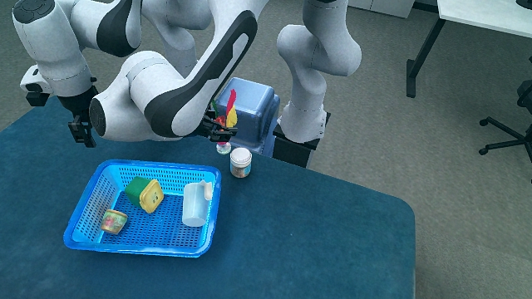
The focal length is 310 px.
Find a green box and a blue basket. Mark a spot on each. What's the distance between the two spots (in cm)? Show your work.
Green box: pixel (140, 183), depth ≈ 86.7 cm
Blue basket: pixel (211, 173), depth ≈ 90.2 cm
Offset across the image ≈ 19.6 cm
Depth offset = 90.2 - 86.7 = 3.5 cm
Straight-line distance = √(offset across the image² + depth offset²) = √(19.6² + 3.5²) = 19.9 cm
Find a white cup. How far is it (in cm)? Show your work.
Location: (195, 196)
Edges: (195, 226), (198, 182)
Apparent size = √((198 - 195)² + (226 - 182)²) = 44 px
True size ≈ 12.2 cm
Distance = focal length × true size / apparent size = 310 × 12.2 / 44 = 86.0 cm
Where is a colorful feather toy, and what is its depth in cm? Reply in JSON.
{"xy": [233, 119], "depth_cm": 77.0}
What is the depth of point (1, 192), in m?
0.912
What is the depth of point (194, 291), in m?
0.777
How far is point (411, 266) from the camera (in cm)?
86.9
